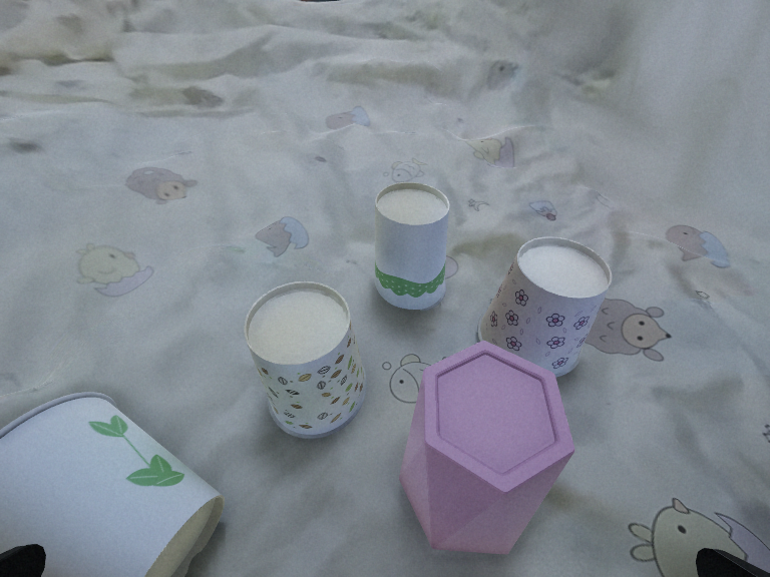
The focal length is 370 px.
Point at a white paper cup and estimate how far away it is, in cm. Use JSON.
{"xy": [409, 229], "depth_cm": 23.1}
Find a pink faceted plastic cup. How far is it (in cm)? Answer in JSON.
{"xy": [469, 434], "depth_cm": 12.1}
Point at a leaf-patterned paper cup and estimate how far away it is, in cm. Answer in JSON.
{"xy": [305, 386], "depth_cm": 18.2}
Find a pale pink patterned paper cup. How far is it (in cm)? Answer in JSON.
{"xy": [562, 312], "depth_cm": 20.6}
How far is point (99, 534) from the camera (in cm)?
13.6
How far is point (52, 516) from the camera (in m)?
0.136
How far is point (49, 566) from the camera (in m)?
0.133
